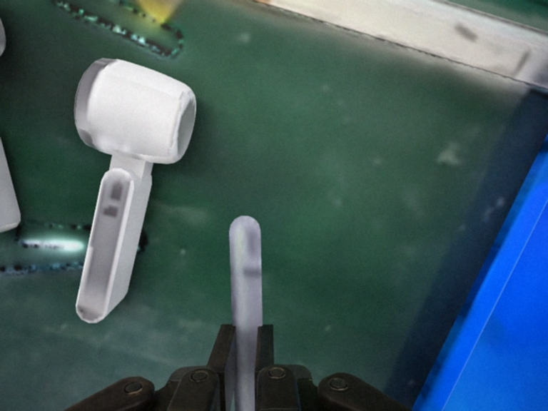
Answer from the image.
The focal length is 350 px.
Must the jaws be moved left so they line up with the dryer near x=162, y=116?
yes
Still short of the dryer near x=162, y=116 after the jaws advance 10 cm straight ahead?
no
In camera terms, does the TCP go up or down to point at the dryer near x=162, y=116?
up
